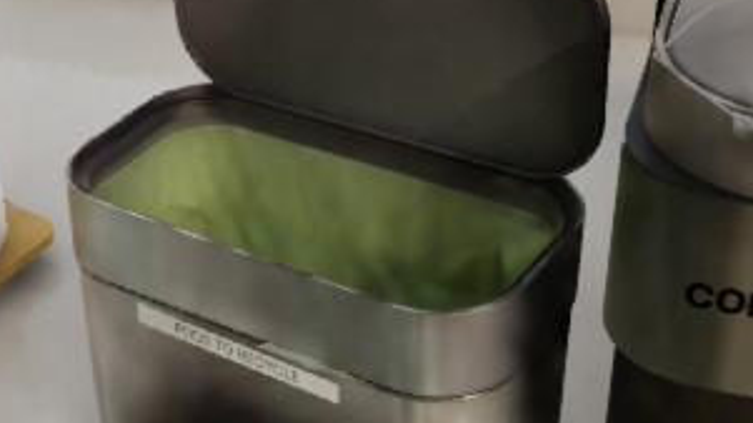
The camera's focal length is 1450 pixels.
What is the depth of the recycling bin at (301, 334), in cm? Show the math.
Actual span: about 24.6 cm
Opposite edges: (70, 224), (577, 295)
Span in pixels = sqrt((577 - 70)^2 + (295 - 224)^2) = 512 px
Distance from the camera = focal length * actual span / span in pixels = 1450 * 24.6 / 512 = 69.7 cm
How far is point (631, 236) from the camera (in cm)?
57.5
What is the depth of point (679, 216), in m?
0.548
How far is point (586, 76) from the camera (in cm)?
64.8
